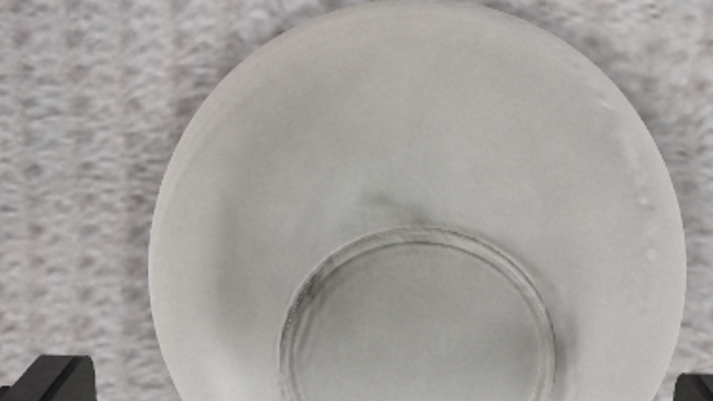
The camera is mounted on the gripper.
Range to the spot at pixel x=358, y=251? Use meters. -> 0.168
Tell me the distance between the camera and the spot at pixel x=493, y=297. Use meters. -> 0.171
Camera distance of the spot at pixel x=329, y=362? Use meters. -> 0.175
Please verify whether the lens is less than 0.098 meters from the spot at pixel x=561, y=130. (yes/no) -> No
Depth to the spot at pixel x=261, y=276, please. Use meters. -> 0.176
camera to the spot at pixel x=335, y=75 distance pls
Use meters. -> 0.185
